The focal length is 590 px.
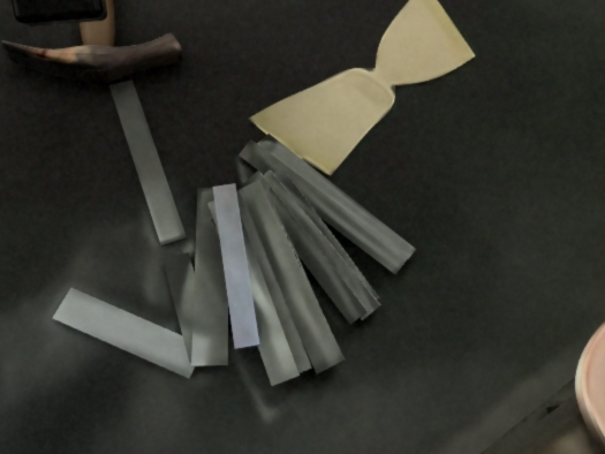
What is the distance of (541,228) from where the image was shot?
1.453 ft

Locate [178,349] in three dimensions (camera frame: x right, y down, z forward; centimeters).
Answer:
(-8.0, 7.8, 37.8)

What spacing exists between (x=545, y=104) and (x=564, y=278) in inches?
6.03

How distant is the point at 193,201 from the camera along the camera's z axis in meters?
0.422

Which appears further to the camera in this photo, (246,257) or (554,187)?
(554,187)

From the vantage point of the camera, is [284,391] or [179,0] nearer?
[284,391]

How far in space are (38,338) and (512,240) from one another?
334 mm

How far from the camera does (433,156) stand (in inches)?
18.02

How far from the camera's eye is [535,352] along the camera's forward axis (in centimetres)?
40.6

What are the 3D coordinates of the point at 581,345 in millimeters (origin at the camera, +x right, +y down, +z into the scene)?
(194, 82, 411)

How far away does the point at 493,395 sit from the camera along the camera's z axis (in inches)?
15.39

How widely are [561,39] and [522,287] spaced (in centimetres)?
24.3

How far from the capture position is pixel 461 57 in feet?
1.627

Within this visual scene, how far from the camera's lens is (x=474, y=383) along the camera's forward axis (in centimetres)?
39.3

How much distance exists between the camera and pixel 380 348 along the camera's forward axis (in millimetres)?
395

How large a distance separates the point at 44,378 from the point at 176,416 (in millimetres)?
85

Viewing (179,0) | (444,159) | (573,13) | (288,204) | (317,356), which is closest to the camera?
(317,356)
